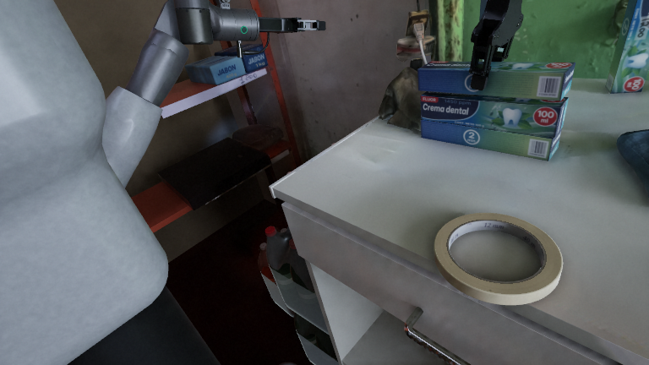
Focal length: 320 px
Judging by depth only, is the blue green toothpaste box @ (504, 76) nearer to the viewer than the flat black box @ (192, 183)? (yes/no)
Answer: Yes.
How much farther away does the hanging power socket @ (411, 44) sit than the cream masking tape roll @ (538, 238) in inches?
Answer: Approx. 18.9 in.
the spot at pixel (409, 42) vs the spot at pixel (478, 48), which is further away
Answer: The spot at pixel (409, 42).
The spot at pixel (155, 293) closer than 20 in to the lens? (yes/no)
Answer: Yes.
